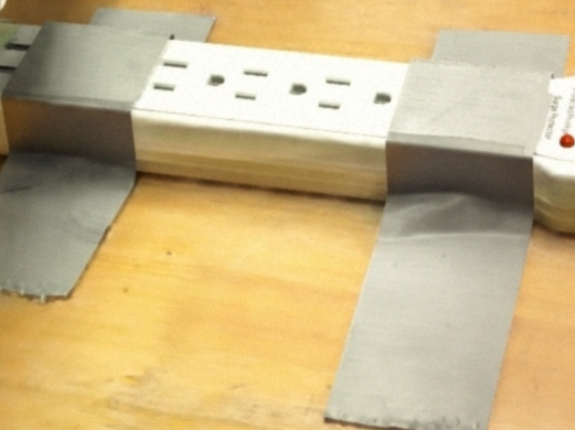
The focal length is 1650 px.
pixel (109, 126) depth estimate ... 54.7 centimeters
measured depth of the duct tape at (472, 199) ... 52.6 centimeters
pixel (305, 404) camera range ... 48.2 centimeters
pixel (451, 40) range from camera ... 60.0 centimeters
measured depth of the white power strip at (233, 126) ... 53.5 centimeters
